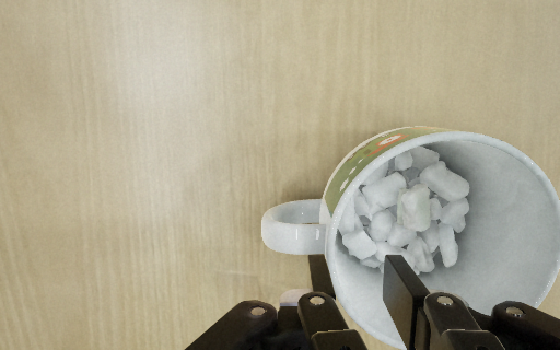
how much up/down does the arm need to go, in the gripper's frame, to face point (x=439, y=198) straight on
[cm] 0.9 cm up.
Before grasping point (x=81, y=23), what lateral and vertical alignment move is needed, in cm? 16.3 cm left and 12.2 cm up.
Point (x=439, y=198), left or right of the fingertips, and how much, in cm? 7.4 cm right.
how far is the hand from point (x=141, y=172) at the finger tips
[cm] 17.7 cm.
Would point (x=439, y=198) remain out ahead of the end effector after it moves 20 cm forward? True or false? False.
